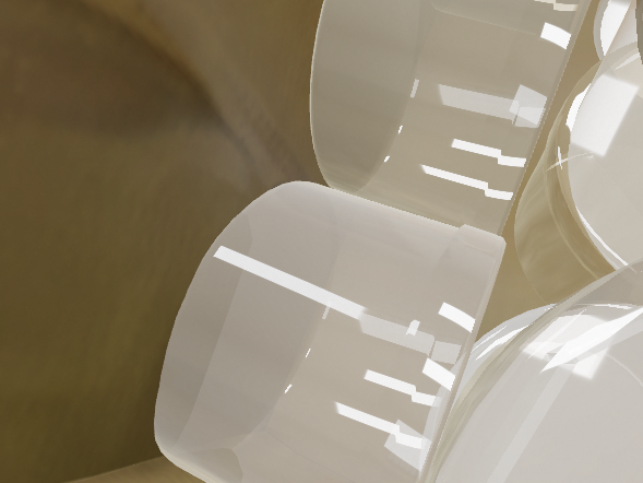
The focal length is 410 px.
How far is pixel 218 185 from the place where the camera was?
0.305 feet

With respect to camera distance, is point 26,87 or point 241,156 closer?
point 26,87

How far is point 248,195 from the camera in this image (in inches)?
4.10

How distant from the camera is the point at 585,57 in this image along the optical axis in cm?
18.6

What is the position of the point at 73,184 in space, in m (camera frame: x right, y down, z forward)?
(-0.033, -0.007, 0.065)

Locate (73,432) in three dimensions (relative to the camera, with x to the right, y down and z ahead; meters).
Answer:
(-0.040, 0.033, 0.075)

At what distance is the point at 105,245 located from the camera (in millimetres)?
70

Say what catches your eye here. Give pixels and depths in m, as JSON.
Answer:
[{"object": "clear container", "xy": [452, 21], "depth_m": 0.093}]

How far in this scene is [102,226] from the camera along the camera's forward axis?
0.228 feet

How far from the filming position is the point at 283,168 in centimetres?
11.8

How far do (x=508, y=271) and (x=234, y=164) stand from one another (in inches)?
4.90

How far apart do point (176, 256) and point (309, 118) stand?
6.1cm

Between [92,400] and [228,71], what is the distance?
2.55 inches

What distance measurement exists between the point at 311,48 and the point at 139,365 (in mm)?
89

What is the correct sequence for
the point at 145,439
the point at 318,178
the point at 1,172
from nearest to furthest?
the point at 1,172, the point at 145,439, the point at 318,178

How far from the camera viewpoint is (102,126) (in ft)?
0.220

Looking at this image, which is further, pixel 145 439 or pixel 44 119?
pixel 145 439

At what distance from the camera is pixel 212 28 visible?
0.082m
